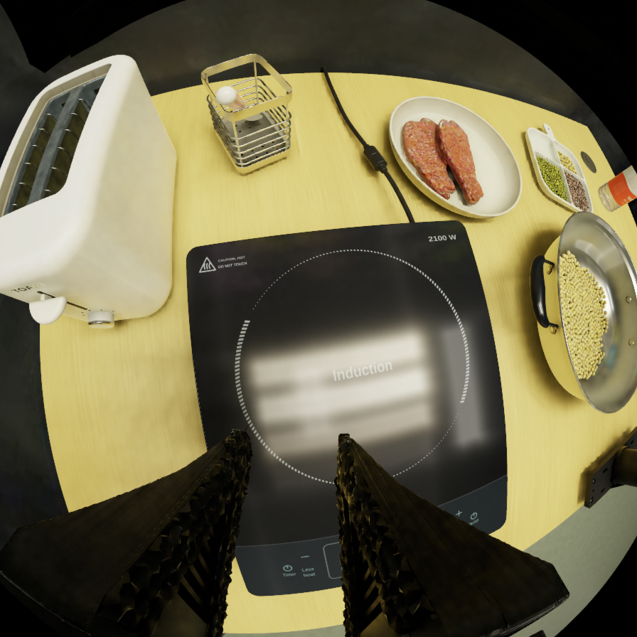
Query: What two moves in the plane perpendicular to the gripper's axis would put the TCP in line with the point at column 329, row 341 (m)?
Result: Right by 0.021 meters, then down by 0.023 meters.
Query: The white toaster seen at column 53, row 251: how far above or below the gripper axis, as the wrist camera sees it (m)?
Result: Up by 0.065 meters.
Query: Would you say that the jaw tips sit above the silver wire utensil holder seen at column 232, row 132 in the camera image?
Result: No.
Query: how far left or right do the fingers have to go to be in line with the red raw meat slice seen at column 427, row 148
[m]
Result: Right by 0.161 meters.
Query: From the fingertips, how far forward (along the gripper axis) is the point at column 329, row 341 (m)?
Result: 0.147 meters.
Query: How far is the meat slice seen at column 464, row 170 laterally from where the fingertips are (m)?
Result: Right by 0.209 meters.
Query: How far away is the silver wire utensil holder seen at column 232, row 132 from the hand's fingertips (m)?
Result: 0.366 meters.
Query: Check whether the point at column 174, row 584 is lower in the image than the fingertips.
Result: Yes.
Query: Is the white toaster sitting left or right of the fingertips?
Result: Left.
